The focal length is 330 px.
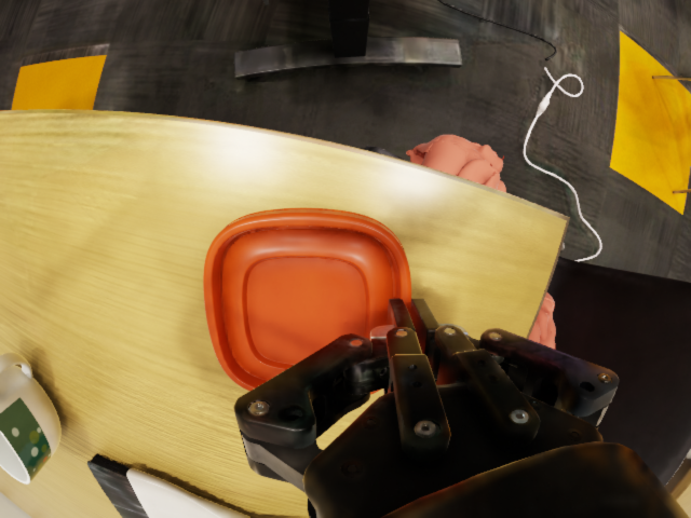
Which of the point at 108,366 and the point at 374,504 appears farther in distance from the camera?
the point at 108,366

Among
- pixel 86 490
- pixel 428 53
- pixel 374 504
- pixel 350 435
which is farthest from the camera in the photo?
pixel 428 53

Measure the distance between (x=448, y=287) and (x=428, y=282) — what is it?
0.048ft

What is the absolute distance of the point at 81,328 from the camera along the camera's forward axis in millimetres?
207

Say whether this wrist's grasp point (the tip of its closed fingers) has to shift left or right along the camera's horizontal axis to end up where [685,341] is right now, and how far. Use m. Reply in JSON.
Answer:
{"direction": "right", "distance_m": 0.341}

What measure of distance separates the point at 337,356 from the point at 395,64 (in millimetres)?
841

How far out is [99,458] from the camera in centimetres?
23.8

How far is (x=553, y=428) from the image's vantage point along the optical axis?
6.8 centimetres

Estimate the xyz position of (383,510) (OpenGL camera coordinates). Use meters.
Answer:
(0.008, -0.051, -0.052)

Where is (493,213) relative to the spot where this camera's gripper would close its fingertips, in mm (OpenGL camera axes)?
(62, 58, -20)

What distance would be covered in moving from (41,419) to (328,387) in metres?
0.327

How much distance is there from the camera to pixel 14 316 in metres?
0.206

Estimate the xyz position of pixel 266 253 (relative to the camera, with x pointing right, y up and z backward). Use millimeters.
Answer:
(-40, 3, -161)

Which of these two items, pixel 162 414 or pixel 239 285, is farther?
pixel 162 414

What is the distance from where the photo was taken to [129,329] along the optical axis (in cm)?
20.7

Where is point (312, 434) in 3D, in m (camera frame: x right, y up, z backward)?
(-0.009, -0.046, -0.077)

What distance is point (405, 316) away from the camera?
143 millimetres

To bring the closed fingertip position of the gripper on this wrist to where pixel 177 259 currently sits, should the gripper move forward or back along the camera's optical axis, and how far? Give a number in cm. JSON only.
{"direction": "forward", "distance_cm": 2.5}

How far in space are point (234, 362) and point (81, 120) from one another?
21.0 cm

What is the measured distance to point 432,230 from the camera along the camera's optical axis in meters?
0.192

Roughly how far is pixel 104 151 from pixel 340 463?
0.774 ft

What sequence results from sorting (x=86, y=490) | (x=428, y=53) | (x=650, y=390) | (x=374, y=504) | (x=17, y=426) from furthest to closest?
(x=428, y=53), (x=86, y=490), (x=650, y=390), (x=17, y=426), (x=374, y=504)

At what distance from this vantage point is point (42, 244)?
190 millimetres

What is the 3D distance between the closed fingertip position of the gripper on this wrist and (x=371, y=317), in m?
0.018

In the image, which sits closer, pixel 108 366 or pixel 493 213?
pixel 493 213

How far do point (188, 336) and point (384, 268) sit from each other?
14.6 centimetres

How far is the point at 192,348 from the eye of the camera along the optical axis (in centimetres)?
20.9
